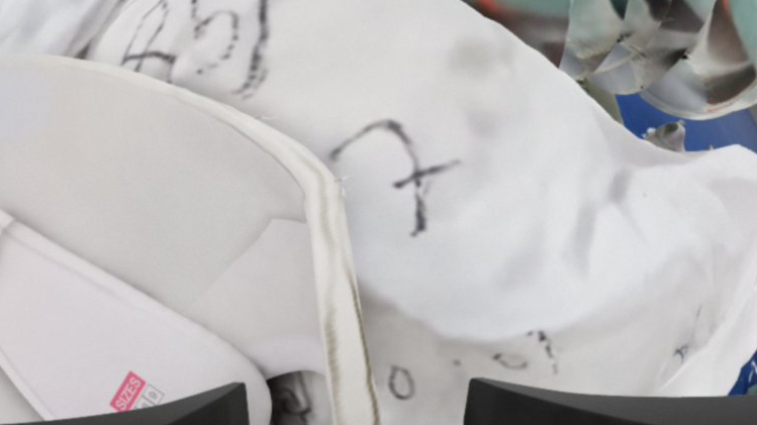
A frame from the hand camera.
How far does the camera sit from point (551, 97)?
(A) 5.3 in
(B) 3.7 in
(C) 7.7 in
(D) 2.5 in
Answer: (A)
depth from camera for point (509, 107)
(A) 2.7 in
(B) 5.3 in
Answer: (B)
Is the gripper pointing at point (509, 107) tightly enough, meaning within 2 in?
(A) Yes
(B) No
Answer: (B)
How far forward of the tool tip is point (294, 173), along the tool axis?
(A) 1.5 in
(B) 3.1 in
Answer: (A)
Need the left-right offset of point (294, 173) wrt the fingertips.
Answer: left by 0.7 in
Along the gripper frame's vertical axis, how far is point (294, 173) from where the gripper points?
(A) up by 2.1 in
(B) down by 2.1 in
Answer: (A)
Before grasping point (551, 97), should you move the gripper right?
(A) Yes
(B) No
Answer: (A)
